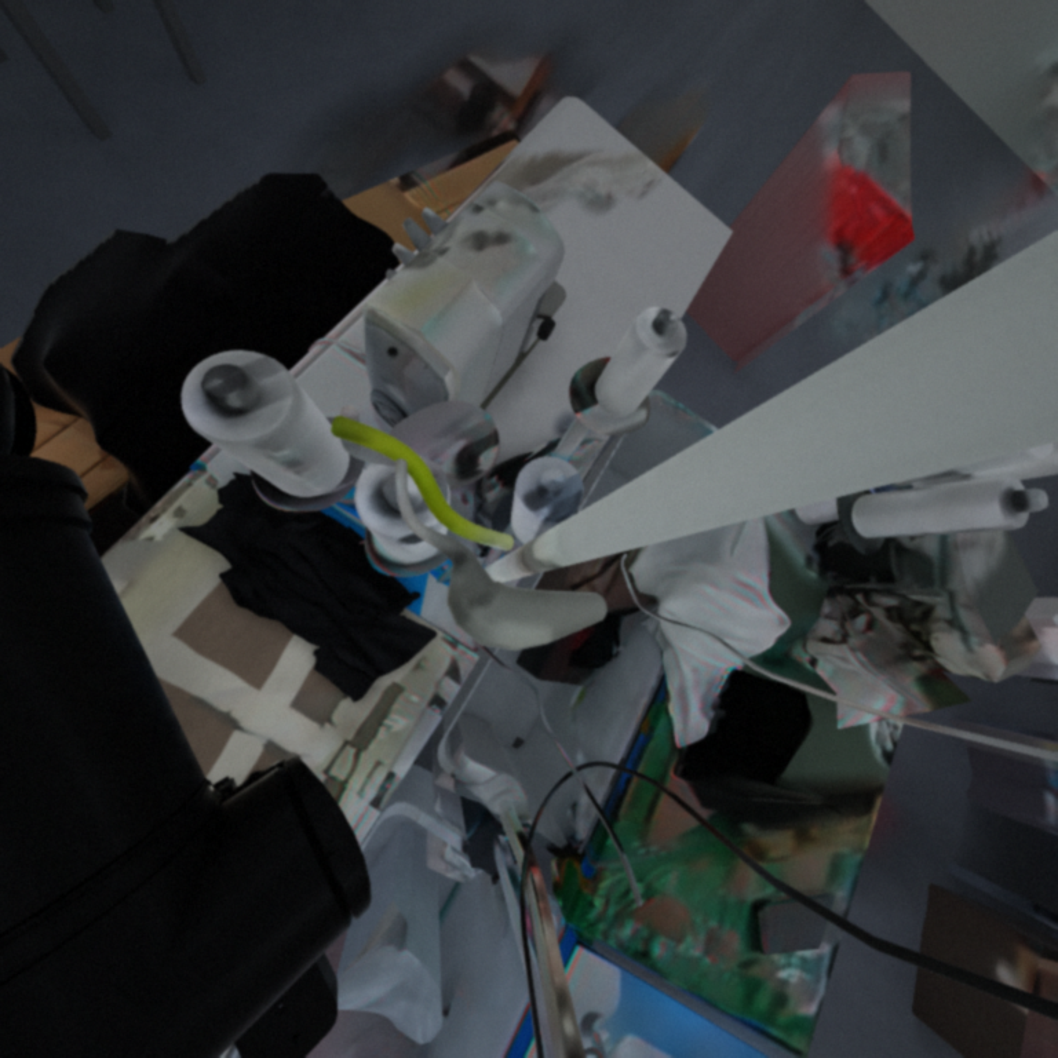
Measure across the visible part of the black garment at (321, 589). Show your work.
Actual size ≈ 35.5 cm
Endpoints: (217, 500), (406, 662)
Size in pixels = √((406 - 217)² + (662 - 500)²) = 249 px
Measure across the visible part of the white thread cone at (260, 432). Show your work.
Actual size ≈ 8.4 cm
Endpoints: (241, 462), (296, 381)
Size in pixels = √((296 - 241)² + (462 - 381)²) = 98 px
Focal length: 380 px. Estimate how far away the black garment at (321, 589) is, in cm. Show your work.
Distance = focal length · actual size / size in pixels = 380 · 35.5 / 249 = 54.2 cm
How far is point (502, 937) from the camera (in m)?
0.691
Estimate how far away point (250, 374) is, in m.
0.288
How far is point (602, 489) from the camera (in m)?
1.149
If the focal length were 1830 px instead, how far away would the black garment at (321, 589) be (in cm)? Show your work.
Distance = focal length · actual size / size in pixels = 1830 · 35.5 / 249 = 260.9 cm
